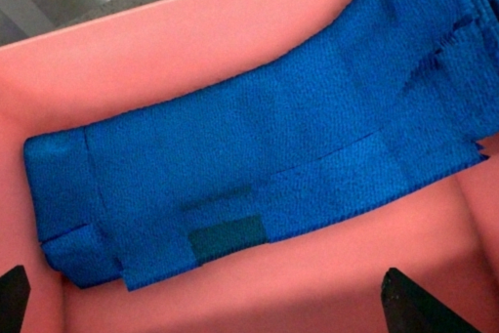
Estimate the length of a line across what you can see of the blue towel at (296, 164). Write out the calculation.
Real span: about 12.0 cm
Opposite edges: (253, 68), (324, 227)
Apparent span = sqrt((324 - 253)^2 + (227 - 68)^2) = 174 px
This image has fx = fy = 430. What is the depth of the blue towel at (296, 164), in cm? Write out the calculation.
Distance from the camera = focal length * real span / apparent span = 430 * 12.0 / 174 = 29.7 cm
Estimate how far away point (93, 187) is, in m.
0.307
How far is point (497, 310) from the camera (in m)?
0.262
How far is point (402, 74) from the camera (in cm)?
24.3
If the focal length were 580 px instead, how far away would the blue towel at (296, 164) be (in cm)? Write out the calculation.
Distance from the camera = focal length * real span / apparent span = 580 * 12.0 / 174 = 40.0 cm
